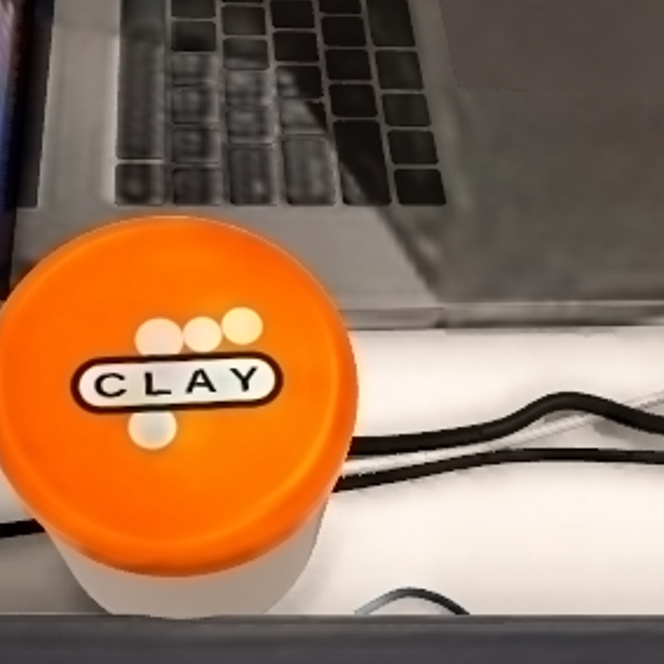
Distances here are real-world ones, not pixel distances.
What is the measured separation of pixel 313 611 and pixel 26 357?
11.0cm

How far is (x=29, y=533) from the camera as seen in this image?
253mm

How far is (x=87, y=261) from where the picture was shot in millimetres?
190

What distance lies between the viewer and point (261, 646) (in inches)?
8.88

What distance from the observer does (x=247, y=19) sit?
0.37 m

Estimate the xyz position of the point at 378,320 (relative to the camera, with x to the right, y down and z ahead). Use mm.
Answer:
(14, -3, 300)

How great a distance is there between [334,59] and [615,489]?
18.0cm

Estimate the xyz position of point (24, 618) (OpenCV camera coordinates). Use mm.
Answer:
(-69, 65, 216)

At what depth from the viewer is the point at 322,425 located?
0.584 feet

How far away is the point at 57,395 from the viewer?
6.95 inches

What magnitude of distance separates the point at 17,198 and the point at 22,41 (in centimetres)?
6.4

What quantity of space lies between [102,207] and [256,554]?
0.530 ft

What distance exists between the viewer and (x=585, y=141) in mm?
346

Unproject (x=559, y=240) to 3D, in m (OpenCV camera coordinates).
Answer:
(0.073, -0.028, 0.318)

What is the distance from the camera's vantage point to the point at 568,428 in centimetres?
28.8

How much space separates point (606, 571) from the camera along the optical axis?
0.27m
